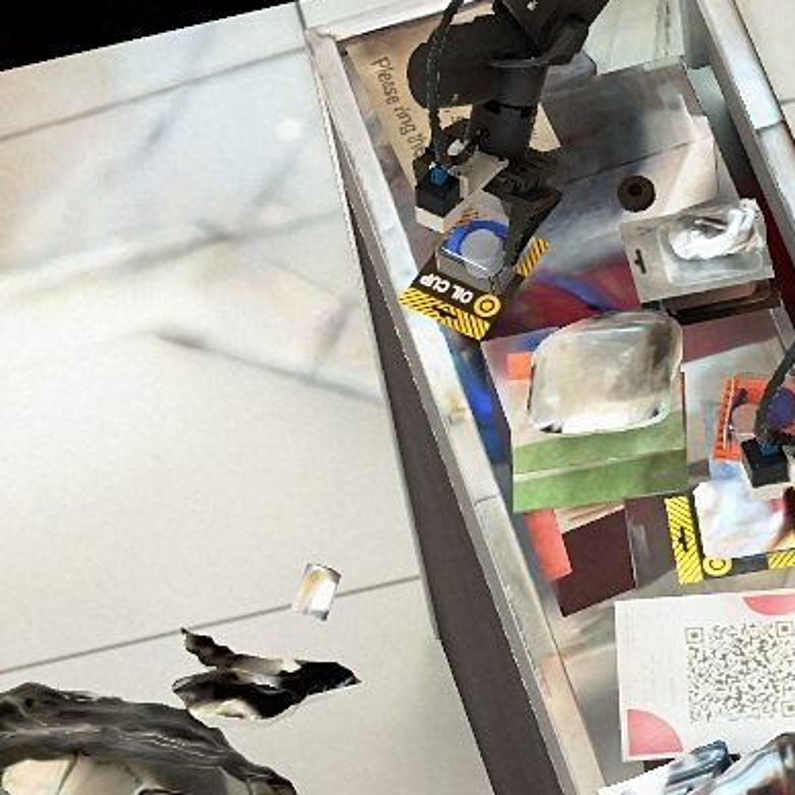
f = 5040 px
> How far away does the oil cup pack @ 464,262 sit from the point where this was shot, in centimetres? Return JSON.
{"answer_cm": 447}
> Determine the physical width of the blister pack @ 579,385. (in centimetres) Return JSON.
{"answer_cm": 15}
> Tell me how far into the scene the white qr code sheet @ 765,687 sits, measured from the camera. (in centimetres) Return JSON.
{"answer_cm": 425}
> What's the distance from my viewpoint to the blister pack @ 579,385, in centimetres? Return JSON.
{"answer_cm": 431}
